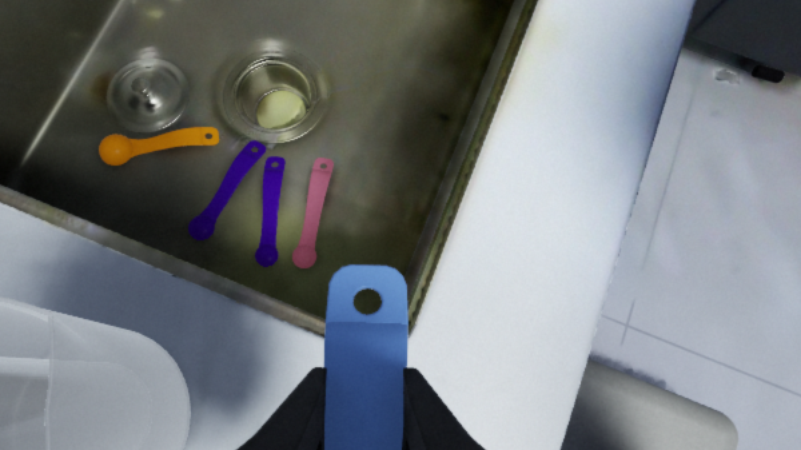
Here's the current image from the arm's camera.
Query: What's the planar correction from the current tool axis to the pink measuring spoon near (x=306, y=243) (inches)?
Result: Left: 2.4in, down: 4.9in
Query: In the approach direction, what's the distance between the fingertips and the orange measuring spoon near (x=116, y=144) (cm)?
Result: 37.5cm
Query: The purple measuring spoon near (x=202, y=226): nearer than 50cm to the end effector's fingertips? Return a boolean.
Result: True
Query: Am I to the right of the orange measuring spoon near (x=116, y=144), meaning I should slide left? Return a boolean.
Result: True
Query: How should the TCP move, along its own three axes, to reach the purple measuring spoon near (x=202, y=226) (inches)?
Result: Left: 6.0in, down: 4.3in, forward: 13.2in
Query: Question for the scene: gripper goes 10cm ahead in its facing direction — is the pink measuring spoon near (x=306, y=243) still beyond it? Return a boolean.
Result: True
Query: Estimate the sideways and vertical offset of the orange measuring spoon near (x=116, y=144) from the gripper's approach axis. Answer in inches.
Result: Left: 9.2in, down: 1.8in
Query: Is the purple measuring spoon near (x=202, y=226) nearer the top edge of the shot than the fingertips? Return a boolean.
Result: True
